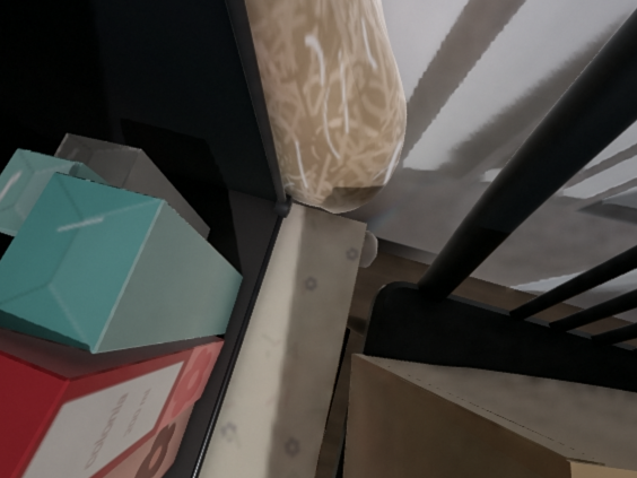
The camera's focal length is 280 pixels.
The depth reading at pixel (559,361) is 31 cm.
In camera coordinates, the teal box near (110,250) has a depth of 10 cm.
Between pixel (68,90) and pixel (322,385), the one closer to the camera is pixel (68,90).
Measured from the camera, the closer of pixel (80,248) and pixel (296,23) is pixel (80,248).
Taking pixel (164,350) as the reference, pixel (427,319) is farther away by 16 cm.
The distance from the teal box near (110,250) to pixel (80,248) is 1 cm.
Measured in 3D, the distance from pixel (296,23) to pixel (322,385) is 30 cm.
